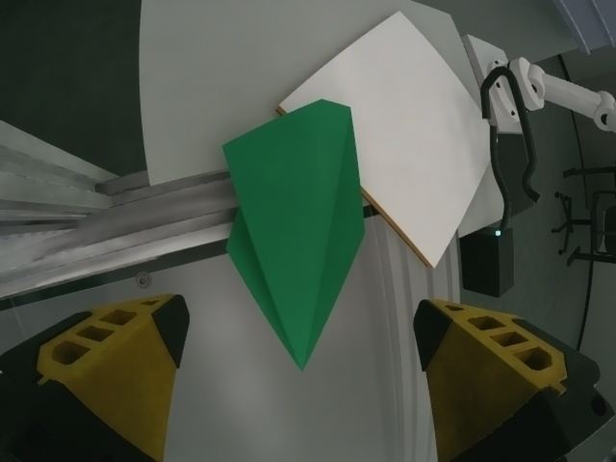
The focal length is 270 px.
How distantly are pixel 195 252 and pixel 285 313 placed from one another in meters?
0.12

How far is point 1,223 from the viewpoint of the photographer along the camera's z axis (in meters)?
0.11

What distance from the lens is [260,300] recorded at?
18.5 cm

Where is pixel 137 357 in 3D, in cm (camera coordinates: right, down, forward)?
(-4.9, 3.6, 6.1)

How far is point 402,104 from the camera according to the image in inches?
8.22

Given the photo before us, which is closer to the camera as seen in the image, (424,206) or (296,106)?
(296,106)

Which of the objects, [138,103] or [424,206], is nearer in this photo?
[424,206]

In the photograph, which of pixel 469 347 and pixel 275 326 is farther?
pixel 275 326

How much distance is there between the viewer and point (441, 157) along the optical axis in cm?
22.5

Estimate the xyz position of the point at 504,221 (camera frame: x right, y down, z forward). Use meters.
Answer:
(0.207, -0.010, 0.233)

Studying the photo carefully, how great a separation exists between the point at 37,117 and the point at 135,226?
3.736 feet

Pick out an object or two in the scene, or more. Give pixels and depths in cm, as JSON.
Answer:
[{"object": "green paper plane", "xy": [286, 206], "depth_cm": 15.4}]

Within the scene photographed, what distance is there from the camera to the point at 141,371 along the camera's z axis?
61mm

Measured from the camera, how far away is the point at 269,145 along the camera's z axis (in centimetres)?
14.3

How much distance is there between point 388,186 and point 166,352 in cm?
18.7

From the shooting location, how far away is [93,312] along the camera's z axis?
65mm

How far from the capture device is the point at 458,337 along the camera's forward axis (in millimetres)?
68

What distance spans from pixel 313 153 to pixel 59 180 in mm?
143
